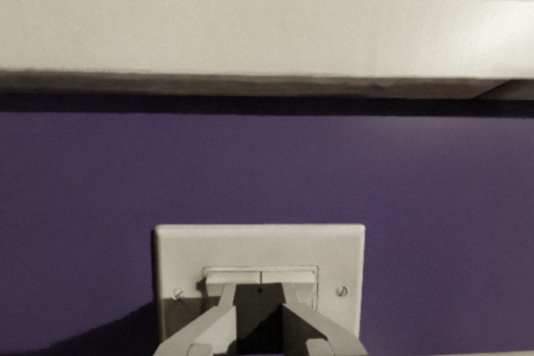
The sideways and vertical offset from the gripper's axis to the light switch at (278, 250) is 1.2cm right and 1.2cm up.
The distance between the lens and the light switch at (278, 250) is 11.2cm.
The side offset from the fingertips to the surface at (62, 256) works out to 11.7cm left.
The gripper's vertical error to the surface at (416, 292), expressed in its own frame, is 2.0cm down.
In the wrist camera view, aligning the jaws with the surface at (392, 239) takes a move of 8.4cm right and 1.6cm up.
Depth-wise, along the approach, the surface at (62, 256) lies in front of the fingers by 3.4cm.
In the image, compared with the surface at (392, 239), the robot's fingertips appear lower.
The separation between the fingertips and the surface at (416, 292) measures 11.0cm.
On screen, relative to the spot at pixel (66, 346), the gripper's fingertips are higher.
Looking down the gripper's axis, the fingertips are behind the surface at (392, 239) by 3.3cm.
